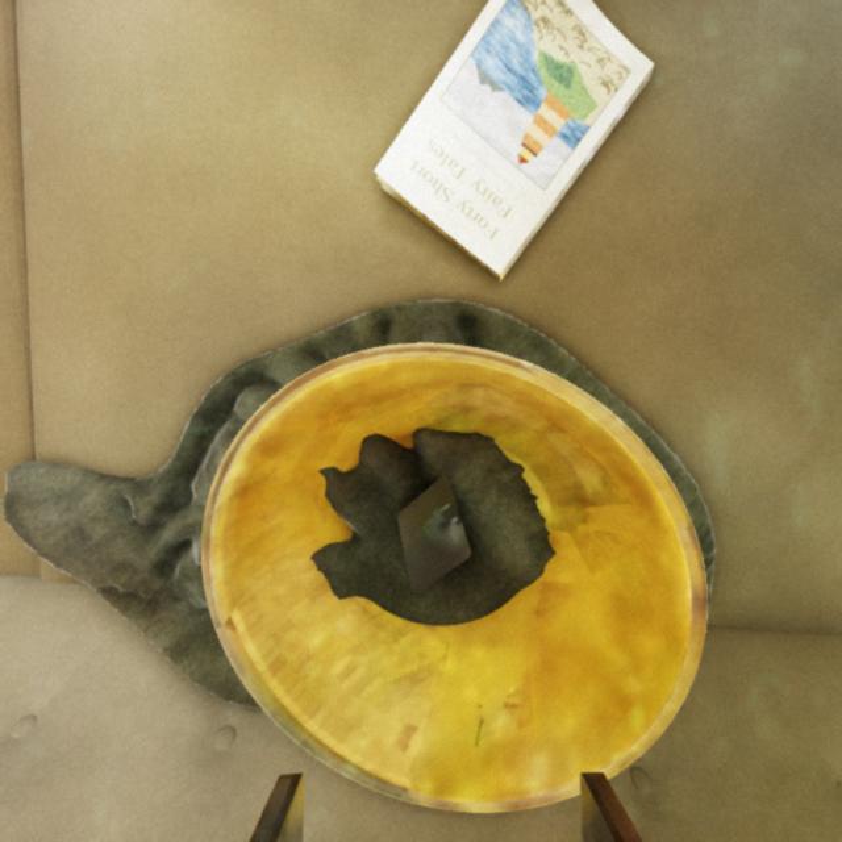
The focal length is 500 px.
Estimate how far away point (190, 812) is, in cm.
33.2
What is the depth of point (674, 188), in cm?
40.6
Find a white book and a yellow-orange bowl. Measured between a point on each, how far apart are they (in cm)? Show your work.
White book: at (522, 94), depth ≈ 37.7 cm
Yellow-orange bowl: at (397, 736), depth ≈ 34.0 cm
Difference across the image ≈ 47.2 cm
Depth difference = 37.7 − 34.0 = 3.7 cm
Distance = √(difference across the image² + depth difference²) = √(47.2² + 3.7²) = 47.3 cm
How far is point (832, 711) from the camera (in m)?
0.42
